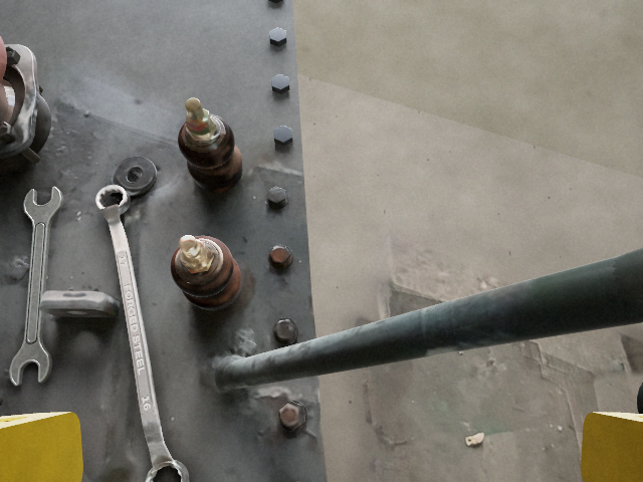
- depth to the silver ring spanner at column 164, row 460: 33.5 centimetres
- the silver open end wrench at column 32, row 331 / the long grey pipe at column 511, row 318 distance: 38.0 centimetres
- lens-to-silver open end wrench at column 32, row 331 distance: 37.4 centimetres
- the long grey pipe at column 511, row 318 depth value: 16.5 centimetres
- estimated depth of the grey metal lug at column 102, row 309: 35.8 centimetres
- depth reading for the small brown bushing at column 218, row 173: 39.7 centimetres
